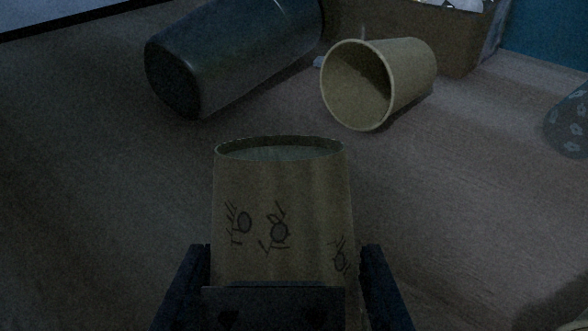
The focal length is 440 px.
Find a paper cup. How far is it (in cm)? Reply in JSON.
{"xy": [356, 71], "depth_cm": 39.4}
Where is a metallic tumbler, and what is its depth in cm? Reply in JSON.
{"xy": [197, 79], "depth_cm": 33.4}
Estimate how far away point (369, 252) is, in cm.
19.0
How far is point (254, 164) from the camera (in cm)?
15.6
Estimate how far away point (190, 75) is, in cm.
33.3
